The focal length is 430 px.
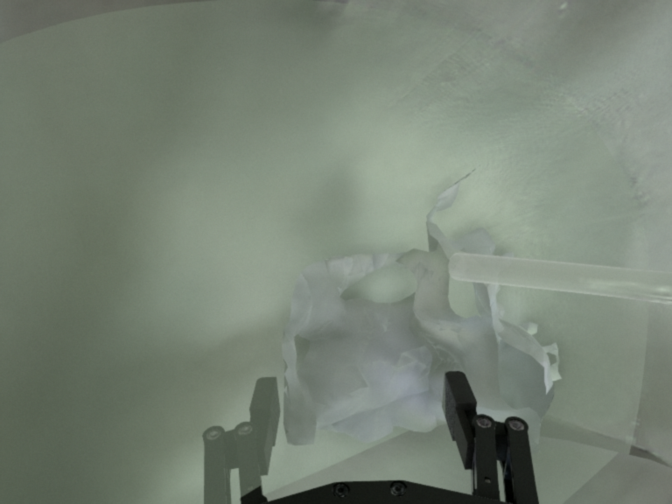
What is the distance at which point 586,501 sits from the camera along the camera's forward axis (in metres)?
0.234

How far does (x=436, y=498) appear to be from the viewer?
4.68 inches

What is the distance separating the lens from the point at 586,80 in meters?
0.201

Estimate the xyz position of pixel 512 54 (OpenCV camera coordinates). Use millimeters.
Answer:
(73, -82, 180)

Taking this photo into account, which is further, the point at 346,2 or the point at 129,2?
the point at 346,2

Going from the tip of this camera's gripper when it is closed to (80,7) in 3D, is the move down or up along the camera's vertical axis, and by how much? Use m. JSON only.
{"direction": "up", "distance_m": 0.111}

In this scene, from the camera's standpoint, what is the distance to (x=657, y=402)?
0.277 metres

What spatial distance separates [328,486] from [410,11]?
0.153 metres

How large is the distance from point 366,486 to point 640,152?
228 mm

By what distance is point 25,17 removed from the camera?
3.46 inches

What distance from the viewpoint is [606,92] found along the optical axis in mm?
208

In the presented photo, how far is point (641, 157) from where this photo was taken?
238 mm

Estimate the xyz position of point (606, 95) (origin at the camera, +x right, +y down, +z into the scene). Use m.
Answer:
(0.131, -0.075, 0.209)

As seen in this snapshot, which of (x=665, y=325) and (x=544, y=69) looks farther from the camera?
(x=665, y=325)

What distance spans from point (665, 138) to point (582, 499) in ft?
0.650

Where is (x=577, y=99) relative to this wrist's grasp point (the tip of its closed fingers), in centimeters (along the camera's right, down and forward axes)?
(10.7, -13.1, 3.5)

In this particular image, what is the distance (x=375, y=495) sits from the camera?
12.0 cm

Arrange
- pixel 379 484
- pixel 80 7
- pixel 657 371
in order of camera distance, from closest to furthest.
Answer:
pixel 80 7
pixel 379 484
pixel 657 371

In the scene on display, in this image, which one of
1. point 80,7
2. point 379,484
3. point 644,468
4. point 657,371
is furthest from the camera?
point 657,371

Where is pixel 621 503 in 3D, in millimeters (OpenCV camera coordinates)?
(155, 137, 236)

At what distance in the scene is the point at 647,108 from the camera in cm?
21.6

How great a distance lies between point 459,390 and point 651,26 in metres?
0.171

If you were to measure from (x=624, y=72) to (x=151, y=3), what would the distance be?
20.2 cm

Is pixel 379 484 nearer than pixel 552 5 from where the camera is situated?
Yes

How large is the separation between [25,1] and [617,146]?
0.258 meters

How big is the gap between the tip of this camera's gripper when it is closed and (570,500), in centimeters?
15.2

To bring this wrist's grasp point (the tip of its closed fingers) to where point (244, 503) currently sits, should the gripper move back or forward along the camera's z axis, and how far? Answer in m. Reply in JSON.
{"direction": "back", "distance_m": 0.051}
